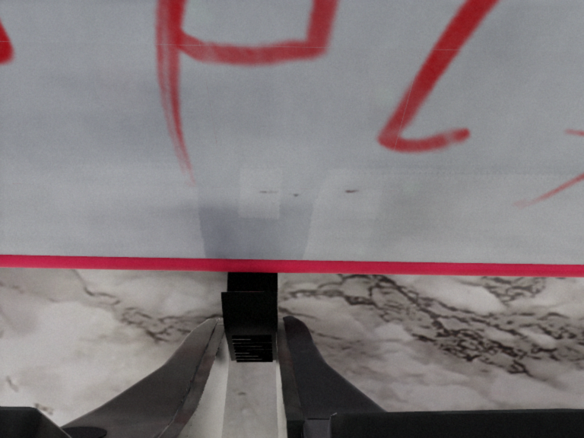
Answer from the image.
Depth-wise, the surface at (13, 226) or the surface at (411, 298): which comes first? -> The surface at (13, 226)
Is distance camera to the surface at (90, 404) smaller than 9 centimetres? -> No
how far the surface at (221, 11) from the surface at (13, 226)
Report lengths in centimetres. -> 7.5 centimetres
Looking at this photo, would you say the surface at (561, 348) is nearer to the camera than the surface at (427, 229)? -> No
